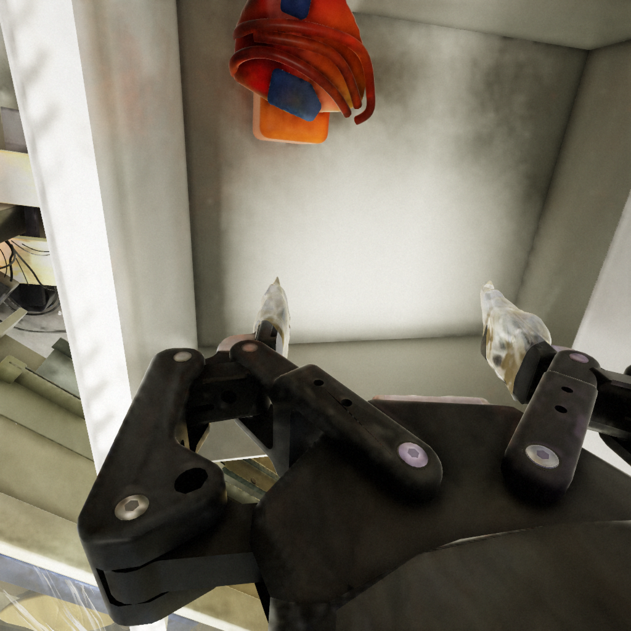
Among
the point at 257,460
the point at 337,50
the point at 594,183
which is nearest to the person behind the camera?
the point at 337,50

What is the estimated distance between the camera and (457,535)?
64mm

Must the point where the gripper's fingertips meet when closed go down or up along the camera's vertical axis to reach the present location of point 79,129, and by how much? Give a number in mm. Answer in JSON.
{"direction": "up", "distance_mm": 38}

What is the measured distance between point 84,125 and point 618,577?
0.14 meters

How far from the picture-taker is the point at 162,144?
23.2 cm

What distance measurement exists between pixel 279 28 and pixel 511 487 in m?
0.27

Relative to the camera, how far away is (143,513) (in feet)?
0.20

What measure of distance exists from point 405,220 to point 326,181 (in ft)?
0.34

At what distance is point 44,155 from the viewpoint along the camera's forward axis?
107 mm

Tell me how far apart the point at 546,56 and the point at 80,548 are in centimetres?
60.2

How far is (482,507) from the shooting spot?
0.227ft

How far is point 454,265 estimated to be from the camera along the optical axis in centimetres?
48.3

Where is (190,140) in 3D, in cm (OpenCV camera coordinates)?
(-12.0, -16.8, 36.4)

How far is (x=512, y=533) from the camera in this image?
39 millimetres

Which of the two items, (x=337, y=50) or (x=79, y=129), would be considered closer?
(x=79, y=129)

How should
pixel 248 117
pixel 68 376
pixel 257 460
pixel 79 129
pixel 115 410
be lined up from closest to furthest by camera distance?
pixel 79 129, pixel 115 410, pixel 68 376, pixel 248 117, pixel 257 460

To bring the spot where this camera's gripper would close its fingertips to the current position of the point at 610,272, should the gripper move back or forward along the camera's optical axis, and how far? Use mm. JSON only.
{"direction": "back", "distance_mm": 25}

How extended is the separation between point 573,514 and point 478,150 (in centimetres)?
44.8

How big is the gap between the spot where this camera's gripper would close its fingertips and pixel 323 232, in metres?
0.26

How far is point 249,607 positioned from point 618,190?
0.52m

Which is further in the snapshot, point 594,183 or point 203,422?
point 594,183

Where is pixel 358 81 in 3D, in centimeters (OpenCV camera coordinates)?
(3.0, -16.6, 26.9)

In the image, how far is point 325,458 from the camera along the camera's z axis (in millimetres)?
78

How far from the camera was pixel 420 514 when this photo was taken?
67 mm

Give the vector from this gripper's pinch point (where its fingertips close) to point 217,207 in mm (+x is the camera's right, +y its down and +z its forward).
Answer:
(-132, -98, 210)

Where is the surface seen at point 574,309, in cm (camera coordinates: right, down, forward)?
(30.0, -0.7, 43.9)

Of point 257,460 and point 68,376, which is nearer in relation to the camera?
point 68,376
